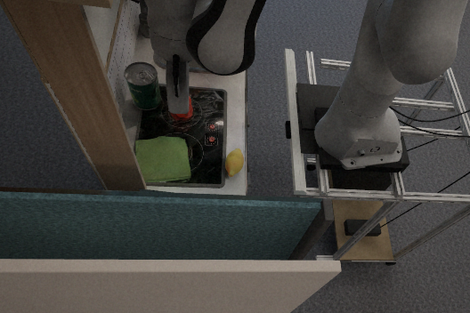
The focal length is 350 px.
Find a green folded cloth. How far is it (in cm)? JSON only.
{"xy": [158, 153], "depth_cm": 74.1}
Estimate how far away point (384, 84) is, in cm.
64.9
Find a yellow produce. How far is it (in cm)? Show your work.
Pixel: (236, 157)
Edges: (234, 149), (234, 174)
Apparent size = 174 - 149 = 25 px
Real size ≈ 5.6 cm
Depth = focal length × real size / apparent size = 350 × 5.6 / 25 = 78.4 cm
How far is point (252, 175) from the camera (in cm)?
152.3
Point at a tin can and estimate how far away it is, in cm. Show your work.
Pixel: (133, 74)
Edges: (129, 90), (158, 81)
Apparent size = √((158 - 129)² + (90 - 81)²) = 30 px
Real size ≈ 6.5 cm
Depth = focal length × real size / apparent size = 350 × 6.5 / 30 = 75.8 cm
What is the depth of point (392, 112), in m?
0.822
